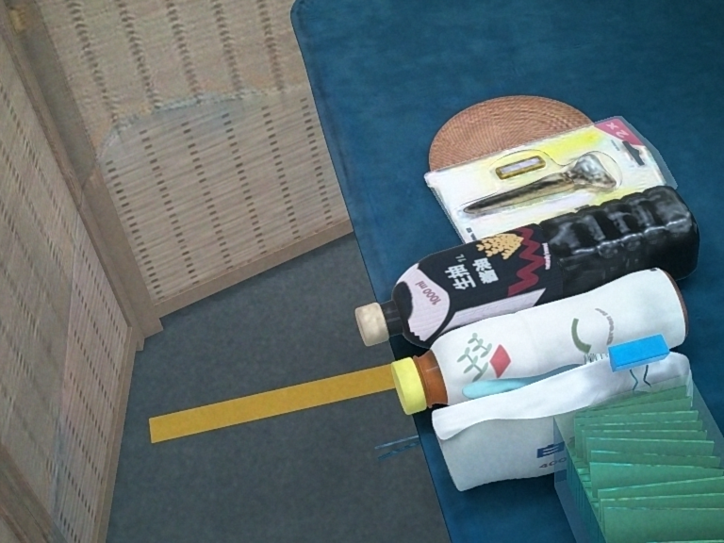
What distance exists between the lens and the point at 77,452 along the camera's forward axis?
170.4 centimetres

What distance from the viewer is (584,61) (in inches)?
47.12

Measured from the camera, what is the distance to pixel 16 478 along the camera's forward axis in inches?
58.02

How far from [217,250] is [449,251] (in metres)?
1.07

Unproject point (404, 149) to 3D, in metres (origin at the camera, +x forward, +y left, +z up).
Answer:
(1.147, -0.040, 0.114)

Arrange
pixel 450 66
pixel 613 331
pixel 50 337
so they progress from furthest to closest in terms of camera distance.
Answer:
pixel 50 337
pixel 450 66
pixel 613 331

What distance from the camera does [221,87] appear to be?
1.78 metres

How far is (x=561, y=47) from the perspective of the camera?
1.22 m

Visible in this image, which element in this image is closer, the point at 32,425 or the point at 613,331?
the point at 613,331

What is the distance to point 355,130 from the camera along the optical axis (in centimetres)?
117.3

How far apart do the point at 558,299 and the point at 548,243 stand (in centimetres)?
4.4

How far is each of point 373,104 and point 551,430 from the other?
0.46 metres

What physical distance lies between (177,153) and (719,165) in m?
0.95

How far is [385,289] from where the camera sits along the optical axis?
1.04m

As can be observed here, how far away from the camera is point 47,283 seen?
1644mm

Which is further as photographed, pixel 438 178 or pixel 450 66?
pixel 450 66

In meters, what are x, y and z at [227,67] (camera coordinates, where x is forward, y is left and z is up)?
(1.767, 0.193, 0.294)

